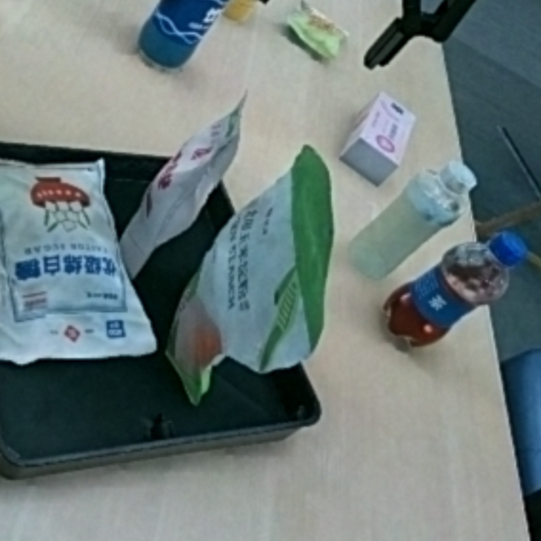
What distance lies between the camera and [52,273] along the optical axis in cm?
57.4

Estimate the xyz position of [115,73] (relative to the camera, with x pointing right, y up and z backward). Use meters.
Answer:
(-0.173, 0.222, -0.824)

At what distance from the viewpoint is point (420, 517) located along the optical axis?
2.344ft

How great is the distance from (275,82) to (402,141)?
179 millimetres

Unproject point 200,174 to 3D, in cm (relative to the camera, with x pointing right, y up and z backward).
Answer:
(-5.5, 7.6, -59.6)

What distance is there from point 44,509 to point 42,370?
9.9 cm

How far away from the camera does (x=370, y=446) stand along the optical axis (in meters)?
0.727

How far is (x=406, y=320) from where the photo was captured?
0.807m

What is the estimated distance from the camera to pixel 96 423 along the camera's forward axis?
573 millimetres

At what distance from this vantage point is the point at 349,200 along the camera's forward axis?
3.059ft

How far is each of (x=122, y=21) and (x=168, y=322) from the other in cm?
42.3

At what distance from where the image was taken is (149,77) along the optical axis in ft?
2.806

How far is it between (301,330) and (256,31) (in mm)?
628

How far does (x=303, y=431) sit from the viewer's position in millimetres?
692
